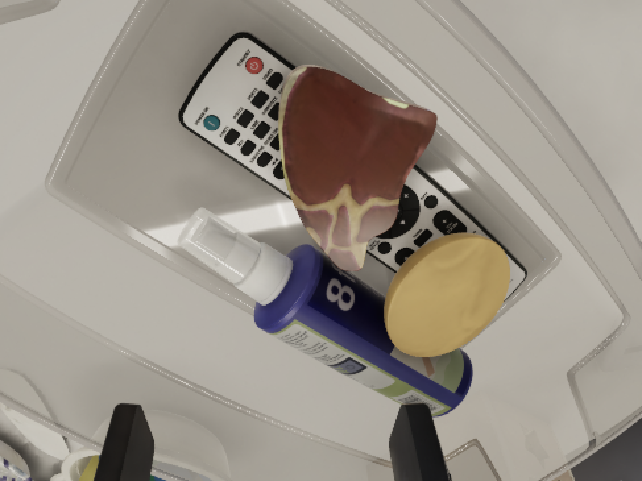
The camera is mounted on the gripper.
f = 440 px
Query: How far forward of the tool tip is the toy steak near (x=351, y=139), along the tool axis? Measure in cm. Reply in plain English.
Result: 9.7 cm from the fingertips.
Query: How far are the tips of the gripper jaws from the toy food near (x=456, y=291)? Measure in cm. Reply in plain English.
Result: Close to 12.9 cm.
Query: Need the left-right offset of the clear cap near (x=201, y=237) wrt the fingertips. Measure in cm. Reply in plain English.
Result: Roughly 3.4 cm left for the clear cap near (x=201, y=237).
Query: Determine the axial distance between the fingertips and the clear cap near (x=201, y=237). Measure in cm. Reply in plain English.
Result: Roughly 9.9 cm.
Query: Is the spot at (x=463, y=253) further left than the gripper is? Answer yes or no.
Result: No
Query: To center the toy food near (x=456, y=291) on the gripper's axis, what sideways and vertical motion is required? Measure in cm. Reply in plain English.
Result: The sideways and vertical offset from the gripper's axis to the toy food near (x=456, y=291) is 8.9 cm right and 3.1 cm down.
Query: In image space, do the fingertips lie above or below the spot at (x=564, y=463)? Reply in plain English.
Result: The fingertips appear above the spot at (x=564, y=463) in the photo.
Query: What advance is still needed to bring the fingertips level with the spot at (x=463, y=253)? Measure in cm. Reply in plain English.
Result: Around 8.9 cm to go.
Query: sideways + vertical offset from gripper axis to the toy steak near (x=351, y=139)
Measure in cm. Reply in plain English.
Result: In gripper coordinates, pointing the fingers straight at the toy steak near (x=351, y=139) calls for a shift of 3.1 cm right and 4.1 cm up.
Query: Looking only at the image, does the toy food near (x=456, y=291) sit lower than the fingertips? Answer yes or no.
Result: No.
